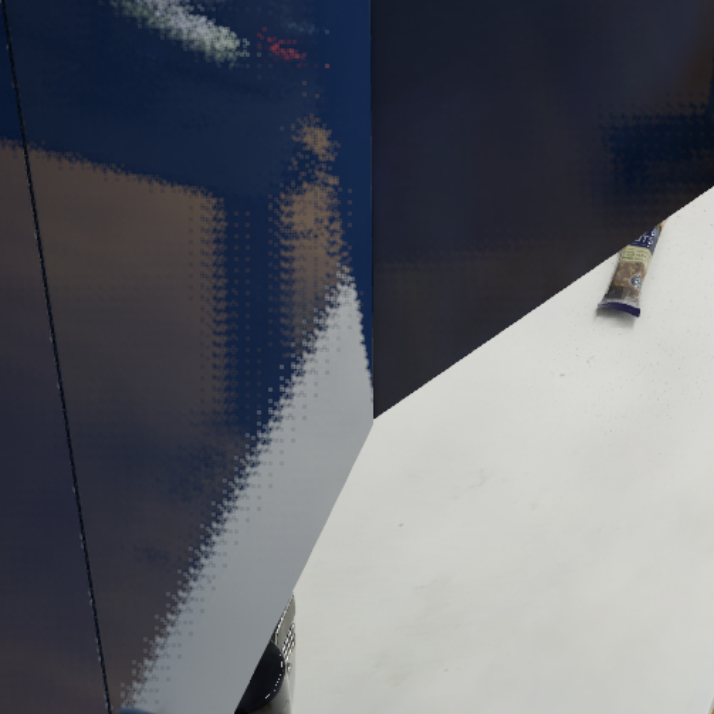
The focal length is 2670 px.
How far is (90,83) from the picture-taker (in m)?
1.255

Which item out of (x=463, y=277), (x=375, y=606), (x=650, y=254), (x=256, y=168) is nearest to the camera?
(x=256, y=168)

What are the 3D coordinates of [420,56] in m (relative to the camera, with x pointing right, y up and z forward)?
(0.042, 0.198, 1.758)

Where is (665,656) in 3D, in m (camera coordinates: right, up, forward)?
(0.294, -0.286, 2.552)

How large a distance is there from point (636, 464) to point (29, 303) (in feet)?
4.957

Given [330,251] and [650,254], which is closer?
[330,251]

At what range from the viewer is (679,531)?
2.645 m

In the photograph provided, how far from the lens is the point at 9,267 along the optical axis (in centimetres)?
122.2

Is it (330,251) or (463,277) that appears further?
(463,277)

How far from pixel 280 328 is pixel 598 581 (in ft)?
3.249

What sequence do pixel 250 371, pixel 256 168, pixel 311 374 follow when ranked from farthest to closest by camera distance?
pixel 311 374, pixel 250 371, pixel 256 168

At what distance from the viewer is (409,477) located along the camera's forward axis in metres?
2.690

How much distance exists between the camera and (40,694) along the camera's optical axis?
143.6 cm

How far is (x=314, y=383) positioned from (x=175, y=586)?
0.235 m

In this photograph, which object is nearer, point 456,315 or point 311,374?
point 311,374

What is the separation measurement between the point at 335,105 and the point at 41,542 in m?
0.418

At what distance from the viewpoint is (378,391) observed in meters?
1.990

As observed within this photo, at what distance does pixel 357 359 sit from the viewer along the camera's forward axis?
190.5 centimetres

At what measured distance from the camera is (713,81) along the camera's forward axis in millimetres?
2052

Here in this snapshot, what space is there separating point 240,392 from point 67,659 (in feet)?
0.808

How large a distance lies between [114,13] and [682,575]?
4.817ft

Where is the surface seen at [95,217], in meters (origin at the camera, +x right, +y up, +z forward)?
(-0.128, 0.068, 1.313)

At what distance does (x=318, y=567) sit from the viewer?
103.20 inches
